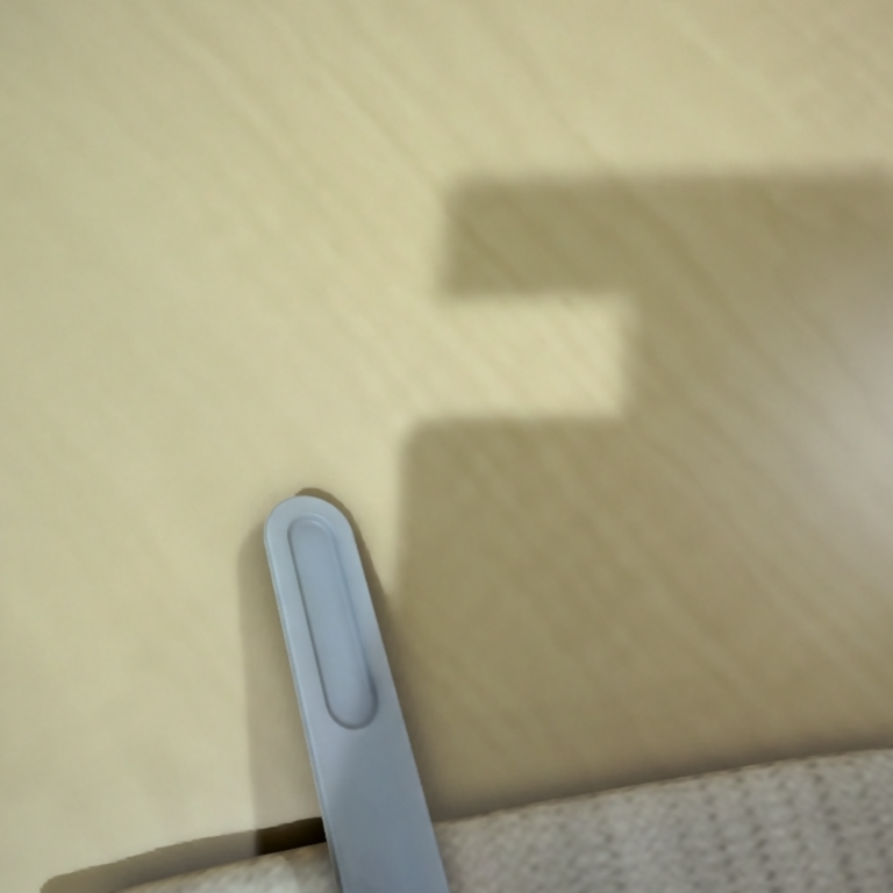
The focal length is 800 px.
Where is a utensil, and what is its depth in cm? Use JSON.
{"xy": [348, 738], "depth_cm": 14.0}
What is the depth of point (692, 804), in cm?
14.3
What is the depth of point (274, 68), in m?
0.200
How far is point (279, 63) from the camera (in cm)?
20.1
